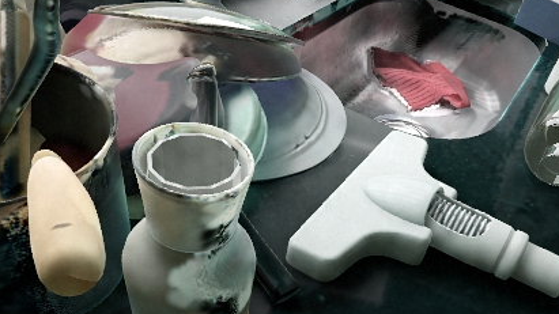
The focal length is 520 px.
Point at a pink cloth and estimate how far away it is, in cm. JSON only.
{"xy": [395, 72], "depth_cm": 92.4}
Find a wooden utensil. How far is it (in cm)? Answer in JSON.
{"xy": [57, 224], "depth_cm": 12.3}
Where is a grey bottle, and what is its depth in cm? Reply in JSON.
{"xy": [201, 297], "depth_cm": 21.3}
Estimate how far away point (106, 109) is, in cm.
31.4
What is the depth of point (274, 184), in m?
0.459
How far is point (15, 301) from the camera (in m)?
0.288
